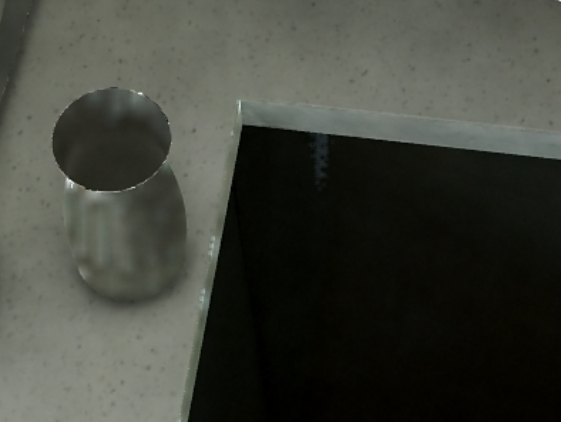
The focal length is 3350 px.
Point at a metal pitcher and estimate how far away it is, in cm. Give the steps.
Position in the image: (113, 146)
Edges: (62, 203), (177, 183)
Size in pixels = sqrt((177 - 62)^2 + (203 - 183)^2) = 117 px
Physical size: about 8.0 cm
Depth = focal length * physical size / size in pixels = 3350 * 8.0 / 117 = 229.1 cm
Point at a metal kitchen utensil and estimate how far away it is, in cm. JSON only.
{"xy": [19, 12], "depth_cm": 249.2}
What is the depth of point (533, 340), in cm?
271.0
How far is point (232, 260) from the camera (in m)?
2.618
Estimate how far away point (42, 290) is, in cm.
237.0
